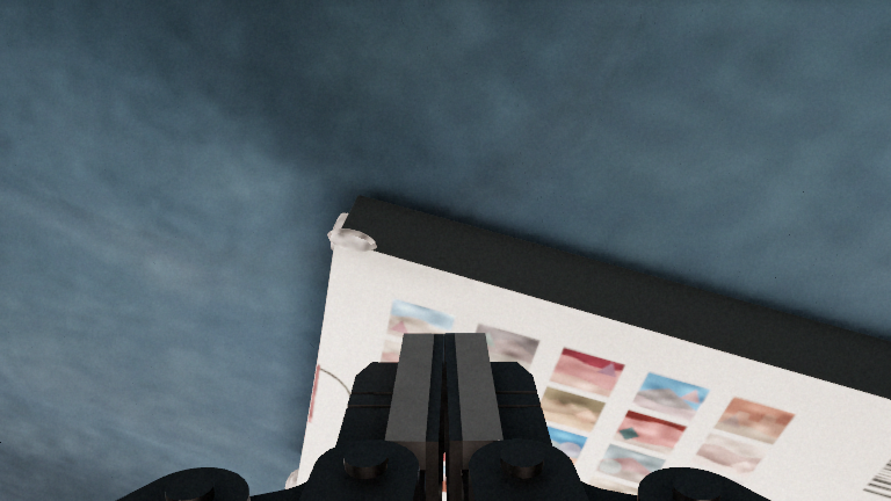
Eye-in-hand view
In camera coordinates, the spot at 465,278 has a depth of 16 cm.
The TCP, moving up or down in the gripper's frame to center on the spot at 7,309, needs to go 2 cm down.
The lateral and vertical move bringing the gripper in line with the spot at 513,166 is 1 cm to the right and 3 cm up.
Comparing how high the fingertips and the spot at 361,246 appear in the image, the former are lower.
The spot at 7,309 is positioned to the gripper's left.
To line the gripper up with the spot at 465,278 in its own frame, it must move 1 cm up.
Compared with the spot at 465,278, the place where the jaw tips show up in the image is lower.
